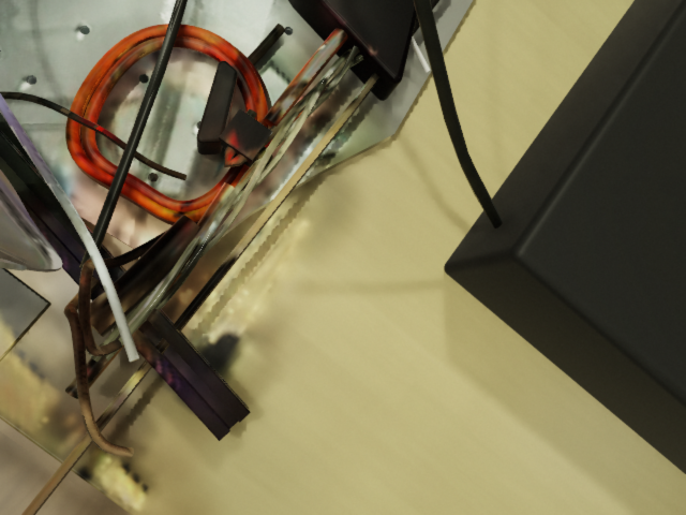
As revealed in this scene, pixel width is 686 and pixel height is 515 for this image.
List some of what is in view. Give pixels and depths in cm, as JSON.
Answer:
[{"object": "orange cord", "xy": [211, 42], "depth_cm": 29.4}]

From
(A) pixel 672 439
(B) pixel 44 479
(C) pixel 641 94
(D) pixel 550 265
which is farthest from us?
(B) pixel 44 479

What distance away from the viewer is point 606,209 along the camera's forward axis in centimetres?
26.8

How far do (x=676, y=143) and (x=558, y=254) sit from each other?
96 mm

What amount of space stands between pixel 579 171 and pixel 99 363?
25.2 centimetres

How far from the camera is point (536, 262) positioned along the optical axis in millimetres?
256

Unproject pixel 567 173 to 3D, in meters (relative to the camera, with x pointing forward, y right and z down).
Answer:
(0.268, 0.112, -0.042)

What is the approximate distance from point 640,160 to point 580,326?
9.1 centimetres

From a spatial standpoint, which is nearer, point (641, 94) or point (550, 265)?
point (550, 265)

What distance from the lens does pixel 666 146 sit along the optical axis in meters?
0.281

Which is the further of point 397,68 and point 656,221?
point 397,68

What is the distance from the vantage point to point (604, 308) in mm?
261

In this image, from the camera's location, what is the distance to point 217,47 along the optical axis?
0.970 ft

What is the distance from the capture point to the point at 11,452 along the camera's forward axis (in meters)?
0.908

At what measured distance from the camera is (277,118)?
0.285 metres

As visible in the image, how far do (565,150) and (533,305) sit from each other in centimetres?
8.6

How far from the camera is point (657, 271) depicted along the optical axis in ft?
0.889

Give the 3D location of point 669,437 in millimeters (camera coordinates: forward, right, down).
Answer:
(320, 194, 107)
